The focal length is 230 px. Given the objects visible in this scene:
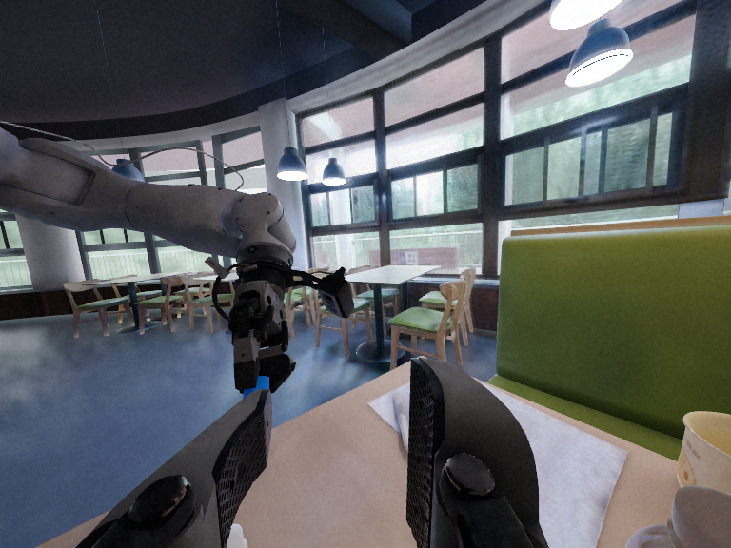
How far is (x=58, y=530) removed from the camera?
0.91 meters

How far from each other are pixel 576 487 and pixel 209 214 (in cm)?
58.7

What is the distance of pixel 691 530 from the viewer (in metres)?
0.09

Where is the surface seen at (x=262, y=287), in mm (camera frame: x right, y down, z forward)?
(-126, 17, 285)

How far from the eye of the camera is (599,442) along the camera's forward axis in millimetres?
325

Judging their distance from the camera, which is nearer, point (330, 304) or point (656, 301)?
point (330, 304)

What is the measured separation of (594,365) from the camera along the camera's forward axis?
0.76 metres

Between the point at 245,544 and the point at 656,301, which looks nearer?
the point at 245,544

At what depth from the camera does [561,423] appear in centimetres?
36.1

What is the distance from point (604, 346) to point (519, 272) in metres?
0.33

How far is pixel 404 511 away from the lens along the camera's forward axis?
0.850ft

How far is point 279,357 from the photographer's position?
0.944ft

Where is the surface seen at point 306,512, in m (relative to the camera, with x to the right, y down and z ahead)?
(-0.066, 0.269, 0.264)

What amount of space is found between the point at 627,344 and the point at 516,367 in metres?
0.33

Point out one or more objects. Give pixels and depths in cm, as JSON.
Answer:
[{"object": "chair", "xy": [431, 323], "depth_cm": 169.1}]

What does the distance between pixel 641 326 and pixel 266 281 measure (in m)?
1.01

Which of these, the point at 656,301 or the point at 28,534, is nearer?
the point at 656,301

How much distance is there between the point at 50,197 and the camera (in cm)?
32.8
